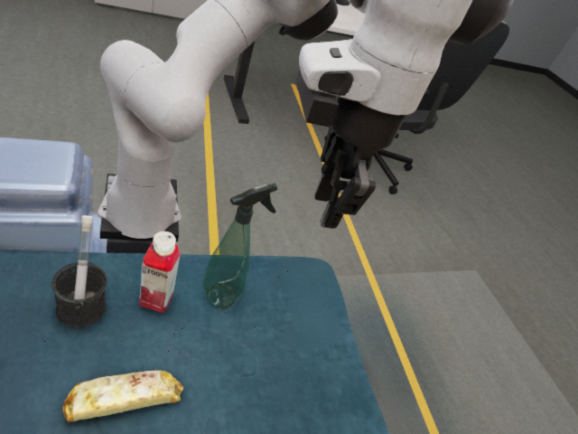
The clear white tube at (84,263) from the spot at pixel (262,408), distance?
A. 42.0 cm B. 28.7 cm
A. 42.0 cm
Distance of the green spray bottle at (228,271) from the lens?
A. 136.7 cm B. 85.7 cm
B. 85.7 cm
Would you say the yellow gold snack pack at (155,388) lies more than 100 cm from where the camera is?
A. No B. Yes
A. No
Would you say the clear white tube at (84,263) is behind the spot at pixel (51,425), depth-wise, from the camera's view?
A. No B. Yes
B. Yes
